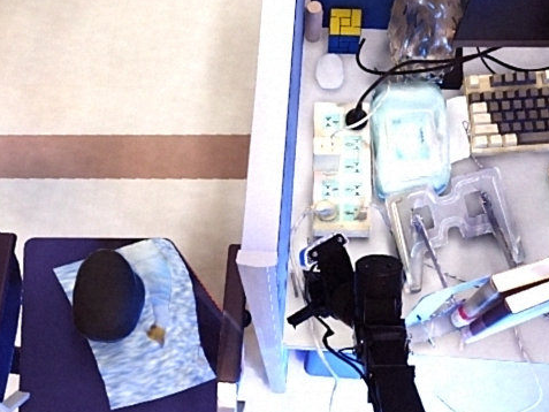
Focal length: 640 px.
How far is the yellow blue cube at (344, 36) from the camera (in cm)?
107.6
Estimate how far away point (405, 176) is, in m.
1.028
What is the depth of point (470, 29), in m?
0.920
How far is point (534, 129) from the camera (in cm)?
106.1
